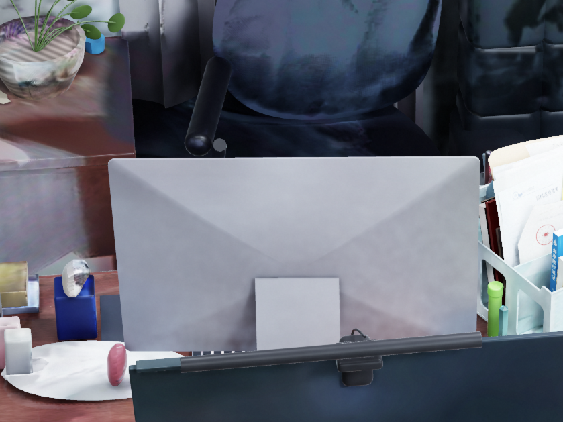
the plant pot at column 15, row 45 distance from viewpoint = 5.52 m
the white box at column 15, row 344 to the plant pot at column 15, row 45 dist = 1.35 m
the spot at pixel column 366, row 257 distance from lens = 4.17 m
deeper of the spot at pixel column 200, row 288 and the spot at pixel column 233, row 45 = the spot at pixel column 233, row 45
